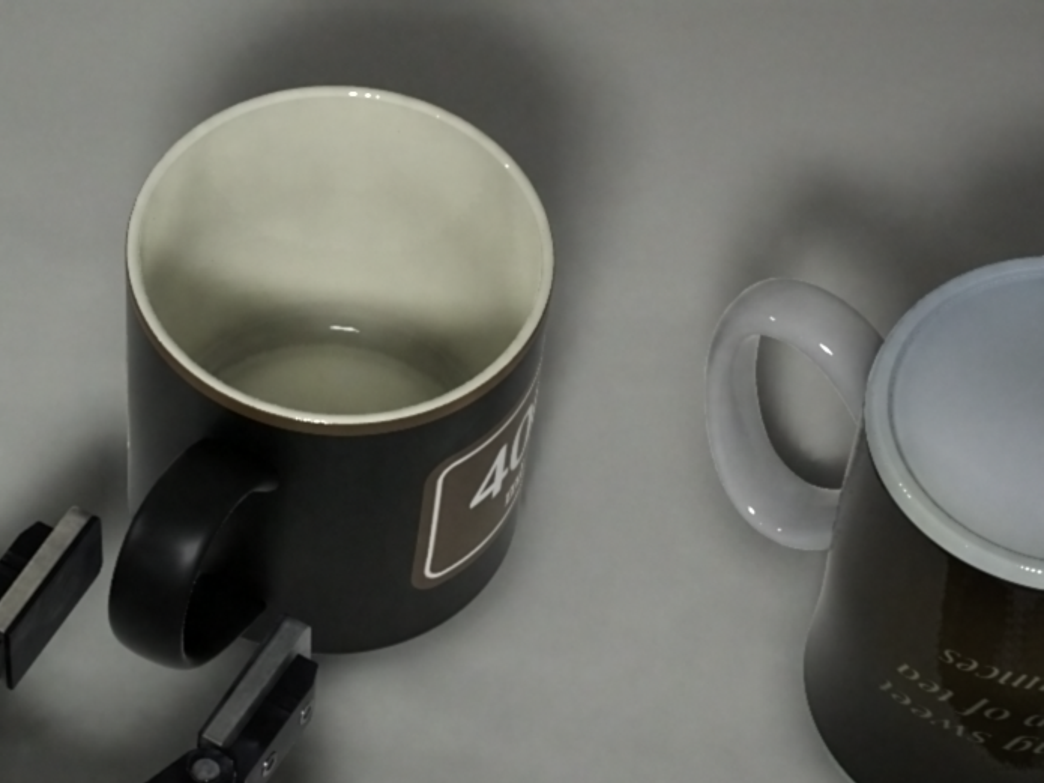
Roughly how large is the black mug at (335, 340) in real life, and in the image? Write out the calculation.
Actual size: about 12.4 cm
Edges: (321, 655), (347, 85)
Apparent size = sqrt((347 - 321)^2 + (655 - 85)^2) = 571 px
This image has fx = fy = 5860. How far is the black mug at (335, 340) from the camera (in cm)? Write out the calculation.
Distance from the camera = focal length * actual size / apparent size = 5860 * 12.4 / 571 = 127.3 cm
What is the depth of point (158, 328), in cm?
122.2
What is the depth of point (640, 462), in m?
1.317
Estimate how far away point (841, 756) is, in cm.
126.5
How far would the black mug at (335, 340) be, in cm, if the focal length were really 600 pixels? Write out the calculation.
Distance from the camera = focal length * actual size / apparent size = 600 * 12.4 / 571 = 13.0 cm
